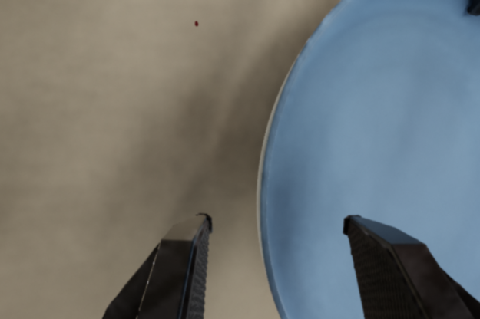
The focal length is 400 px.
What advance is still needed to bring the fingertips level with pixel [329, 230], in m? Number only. 0.060
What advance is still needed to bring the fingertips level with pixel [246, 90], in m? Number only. 0.149
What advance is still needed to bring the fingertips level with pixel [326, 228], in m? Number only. 0.060
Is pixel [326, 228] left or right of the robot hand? right
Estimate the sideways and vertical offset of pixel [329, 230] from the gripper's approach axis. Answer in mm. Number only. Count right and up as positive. [31, -37]
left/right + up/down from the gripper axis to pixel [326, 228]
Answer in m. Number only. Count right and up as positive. [0.029, -0.036]
